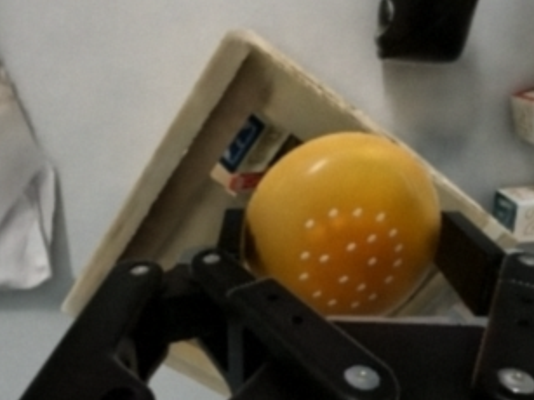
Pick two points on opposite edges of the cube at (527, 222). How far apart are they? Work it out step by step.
Physical span ≈ 3.8 cm
Endpoints: (527, 187), (527, 241)
Span in pixels = 241 - 187 = 54 px
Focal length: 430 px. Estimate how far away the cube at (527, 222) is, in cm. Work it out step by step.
Depth = focal length × physical span / span in pixels = 430 × 3.8 / 54 = 30.3 cm
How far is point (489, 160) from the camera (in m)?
0.31
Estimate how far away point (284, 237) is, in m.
0.15
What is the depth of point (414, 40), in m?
0.23
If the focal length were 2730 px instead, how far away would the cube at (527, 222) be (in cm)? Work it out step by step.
Depth = focal length × physical span / span in pixels = 2730 × 3.8 / 54 = 192.1 cm
